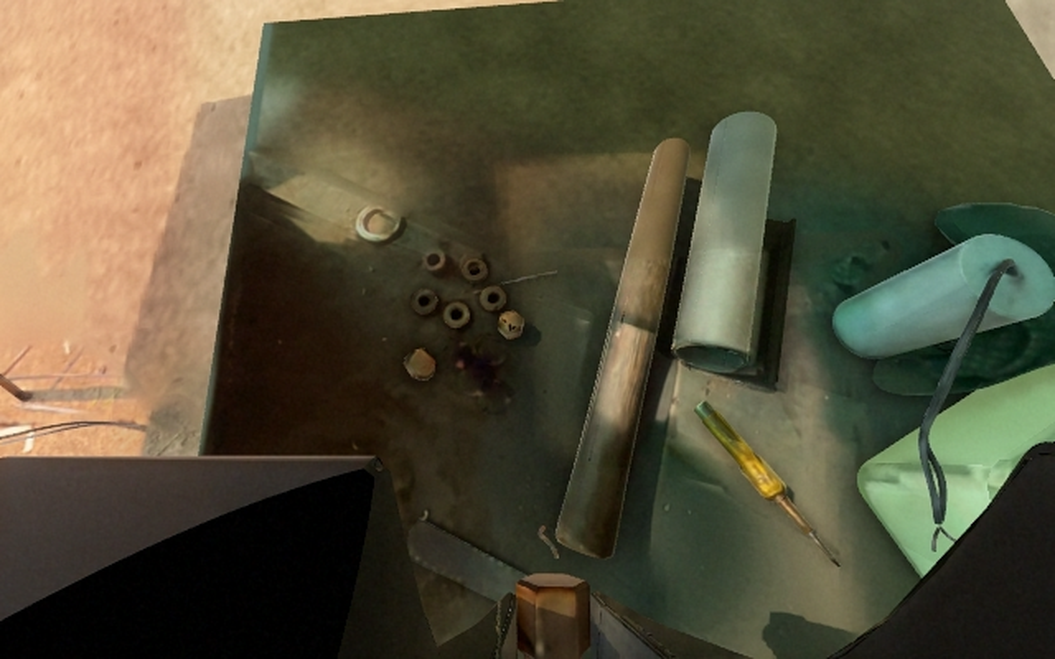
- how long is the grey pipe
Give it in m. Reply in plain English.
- Probably 0.194 meters.
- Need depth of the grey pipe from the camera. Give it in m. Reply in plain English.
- 0.283 meters, roughly.
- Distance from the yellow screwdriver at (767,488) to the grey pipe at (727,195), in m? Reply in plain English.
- Straight line: 0.198 meters.
